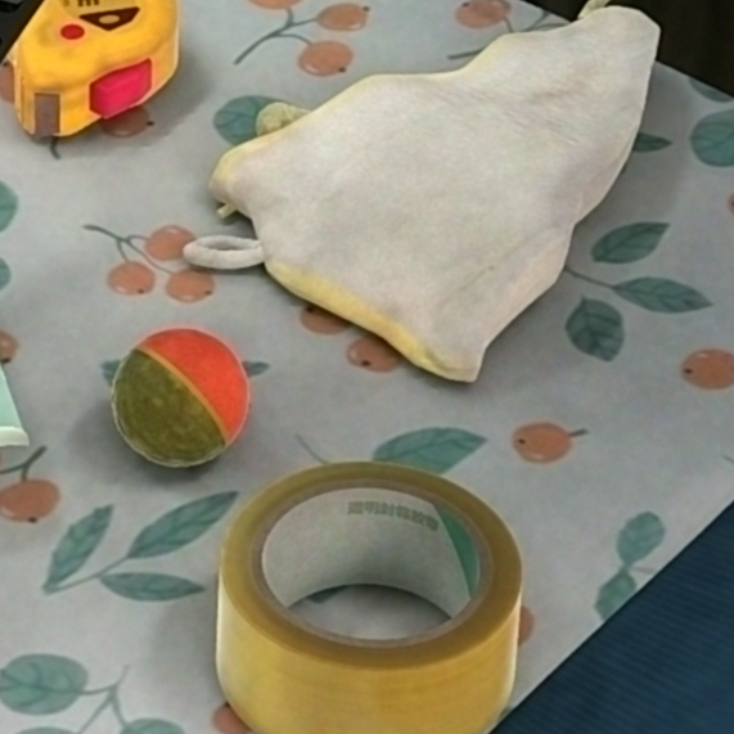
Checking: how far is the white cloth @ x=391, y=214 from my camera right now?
Around 1.58m.
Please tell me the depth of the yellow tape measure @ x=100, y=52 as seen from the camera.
The yellow tape measure @ x=100, y=52 sits about 1.64m away.
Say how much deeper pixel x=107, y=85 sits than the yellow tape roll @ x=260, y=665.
0.24m, approximately.
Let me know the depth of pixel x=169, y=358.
The depth is 1.49m.
